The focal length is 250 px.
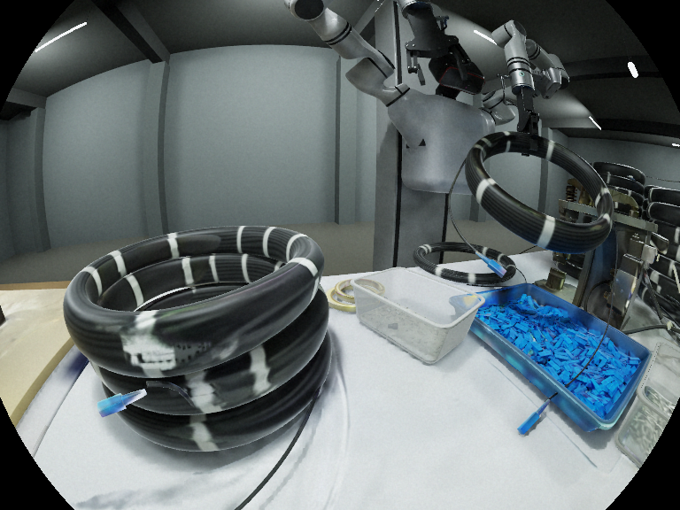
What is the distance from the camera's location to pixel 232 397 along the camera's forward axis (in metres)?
0.154

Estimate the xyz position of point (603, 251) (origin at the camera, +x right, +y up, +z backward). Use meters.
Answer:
(0.502, 0.006, -0.296)

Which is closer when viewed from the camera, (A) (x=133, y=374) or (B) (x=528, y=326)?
(A) (x=133, y=374)

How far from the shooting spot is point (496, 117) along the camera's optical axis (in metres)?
0.607

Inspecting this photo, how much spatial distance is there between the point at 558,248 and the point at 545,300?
0.194 metres

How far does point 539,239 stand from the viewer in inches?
10.44

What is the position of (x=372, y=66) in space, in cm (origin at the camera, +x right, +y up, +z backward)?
(7.8, 45.3, -49.2)

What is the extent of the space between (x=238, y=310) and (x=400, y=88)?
615mm

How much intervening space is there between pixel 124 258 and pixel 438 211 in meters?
0.856

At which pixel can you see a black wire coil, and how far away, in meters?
[426,266], 0.589 meters

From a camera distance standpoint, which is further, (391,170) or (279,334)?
(391,170)

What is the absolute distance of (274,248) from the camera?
353 mm

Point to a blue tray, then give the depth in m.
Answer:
[523, 366], 0.230 m

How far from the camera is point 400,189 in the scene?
2.469ft

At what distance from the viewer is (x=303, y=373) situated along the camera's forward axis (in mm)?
218

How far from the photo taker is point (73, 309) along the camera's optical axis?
0.114 m

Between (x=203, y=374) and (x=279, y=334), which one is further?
(x=279, y=334)

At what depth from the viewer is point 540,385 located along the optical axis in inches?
7.93

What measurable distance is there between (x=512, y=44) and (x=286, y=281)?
0.679 m
